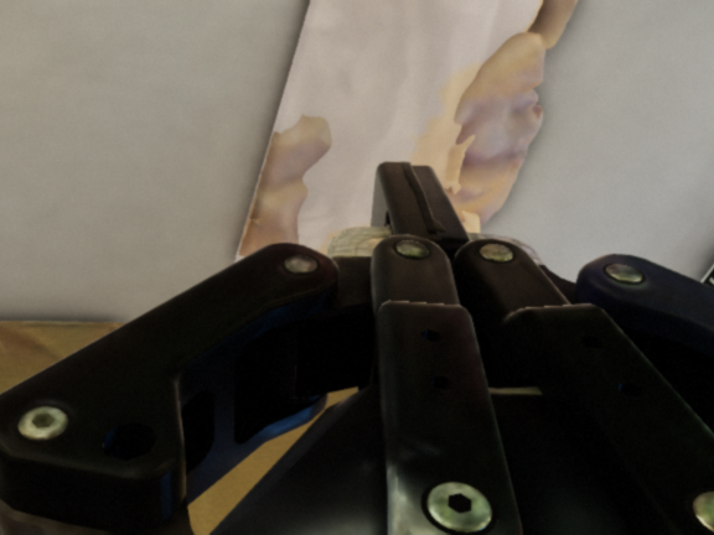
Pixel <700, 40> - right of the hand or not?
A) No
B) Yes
B
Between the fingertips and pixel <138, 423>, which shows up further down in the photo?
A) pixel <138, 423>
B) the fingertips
A
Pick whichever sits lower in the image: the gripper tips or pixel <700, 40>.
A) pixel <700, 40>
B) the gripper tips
B
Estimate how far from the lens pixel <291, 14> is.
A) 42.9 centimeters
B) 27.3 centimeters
A
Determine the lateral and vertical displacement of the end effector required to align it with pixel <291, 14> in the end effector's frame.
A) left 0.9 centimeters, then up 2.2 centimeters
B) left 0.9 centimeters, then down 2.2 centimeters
B
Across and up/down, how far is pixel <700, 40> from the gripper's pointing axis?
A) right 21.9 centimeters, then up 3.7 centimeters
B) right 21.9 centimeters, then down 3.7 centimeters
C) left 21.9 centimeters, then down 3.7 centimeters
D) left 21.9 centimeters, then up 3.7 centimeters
B
